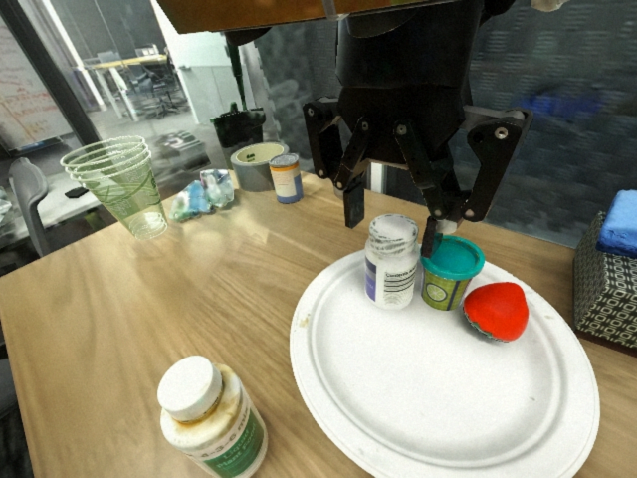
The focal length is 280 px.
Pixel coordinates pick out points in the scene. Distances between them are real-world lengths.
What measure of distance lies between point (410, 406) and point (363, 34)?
8.69 inches

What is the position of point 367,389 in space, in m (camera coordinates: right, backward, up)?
(0.037, -0.212, -0.114)

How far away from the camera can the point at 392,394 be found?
0.208 m

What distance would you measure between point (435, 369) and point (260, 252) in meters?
0.233

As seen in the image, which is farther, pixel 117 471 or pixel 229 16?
pixel 117 471

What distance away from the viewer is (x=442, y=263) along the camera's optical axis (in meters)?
0.239

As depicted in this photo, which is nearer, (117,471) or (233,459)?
(233,459)

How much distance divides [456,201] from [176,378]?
0.182 m

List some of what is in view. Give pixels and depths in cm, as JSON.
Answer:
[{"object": "red strawberry", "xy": [499, 320], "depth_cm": 20.9}, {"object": "white bottle", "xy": [233, 416], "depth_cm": 14.3}]

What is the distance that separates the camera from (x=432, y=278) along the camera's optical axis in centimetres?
24.2

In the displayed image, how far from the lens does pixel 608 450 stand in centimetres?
17.3

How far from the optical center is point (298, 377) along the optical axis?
0.207m

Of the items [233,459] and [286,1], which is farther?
[233,459]

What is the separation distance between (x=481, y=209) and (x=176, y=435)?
19.7cm

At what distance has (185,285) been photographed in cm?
32.7

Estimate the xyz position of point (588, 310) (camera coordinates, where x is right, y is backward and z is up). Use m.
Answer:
(0.201, -0.209, -0.053)

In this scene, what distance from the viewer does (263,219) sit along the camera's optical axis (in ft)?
1.376

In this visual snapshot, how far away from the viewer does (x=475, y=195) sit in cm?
15.8
